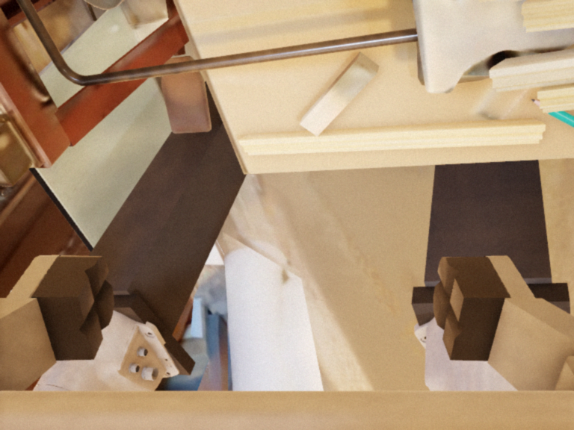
Q: How far should you strafe to line up with the pale wood molding seen at (368,136) (cm)?
A: right: 8.0
Q: The small pale offcut seen at (338,91), left or right of the fingertips, and how much (cm)?
A: right: 4.9
Q: How far across, left or right, is point (26,110) from the jaws (cm)?
A: left: 19.9
Q: Lateral shift needed to align the end effector with point (343,134) (cm)?
A: right: 5.7
Q: Need to know: does aligning with point (39,139) require a leftward move of the jaws? Answer yes or no.
A: yes
